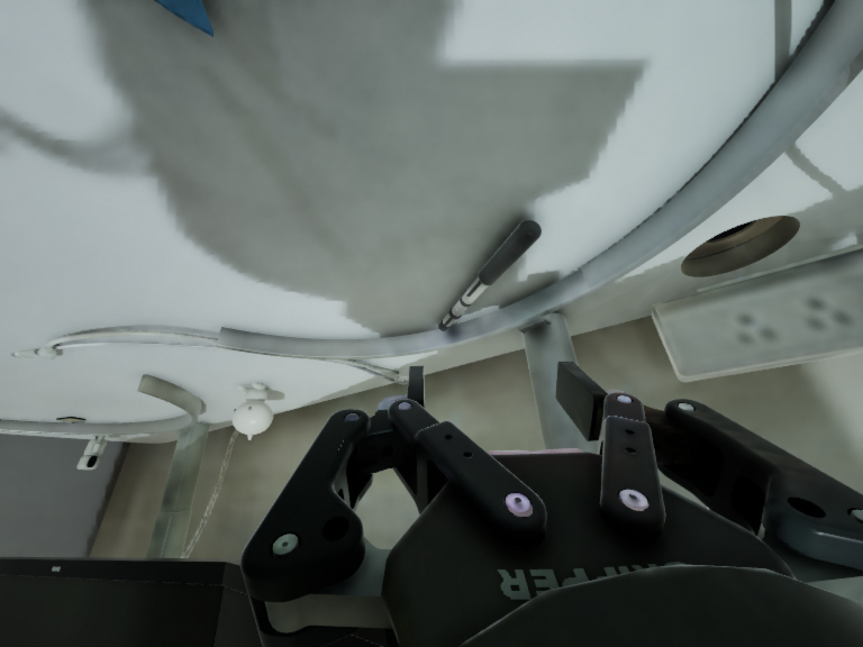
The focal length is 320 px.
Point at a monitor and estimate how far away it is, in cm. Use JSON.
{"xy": [99, 590], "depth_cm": 36.2}
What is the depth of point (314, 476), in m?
0.085
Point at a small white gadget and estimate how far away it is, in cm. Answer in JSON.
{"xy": [94, 456], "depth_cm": 61.0}
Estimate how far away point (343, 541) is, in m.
0.067
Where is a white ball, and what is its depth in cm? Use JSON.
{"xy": [250, 413], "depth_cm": 40.6}
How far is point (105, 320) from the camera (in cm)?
26.7
